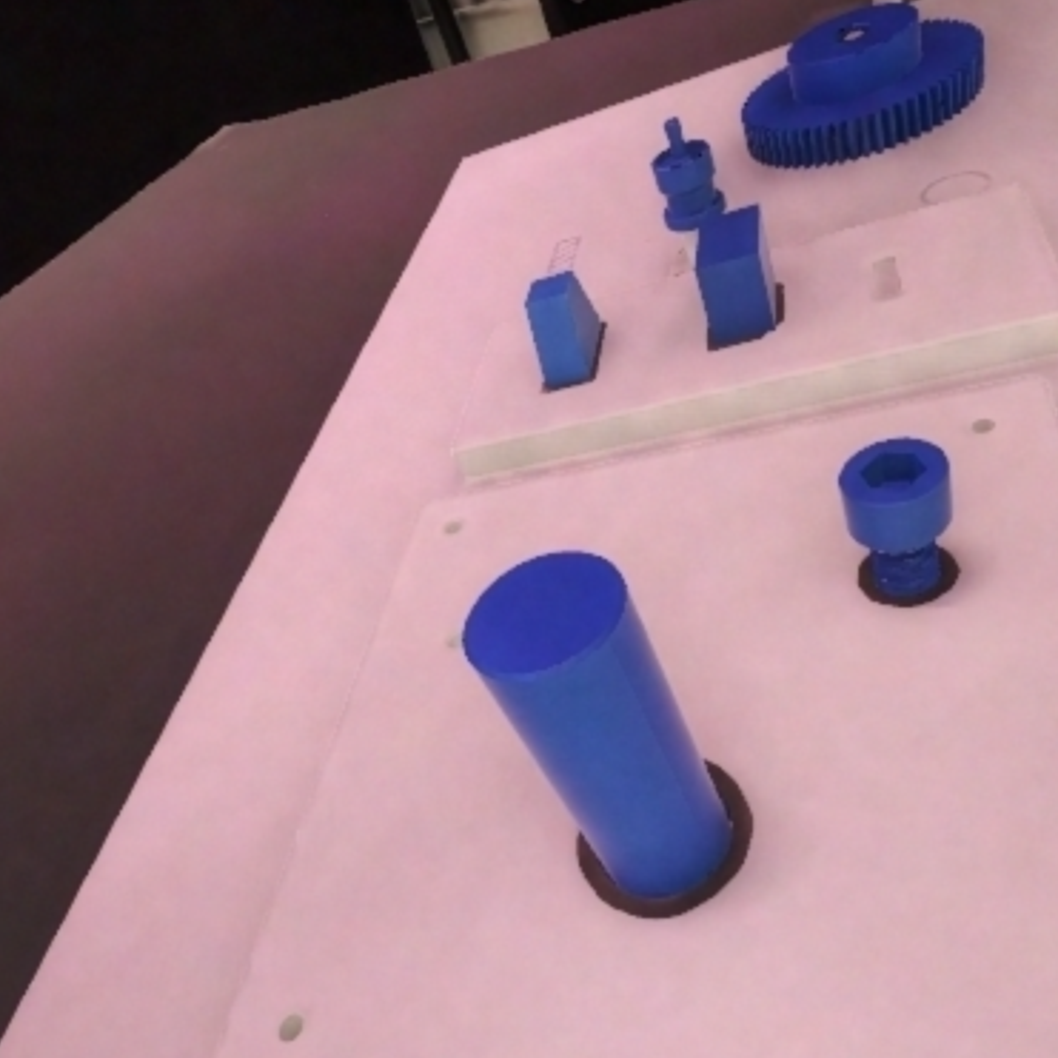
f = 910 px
Question: Judging by the image, how wide do you think the blue cylinder peg at (557, 660) is?
Answer: 1.5cm

Question: Judging by the image, how wide do you think the blue socket-head screw at (905, 506) is?
Answer: 1.3cm

Question: Please tell me how long the blue socket-head screw at (905, 506) is.
Answer: 2.1cm

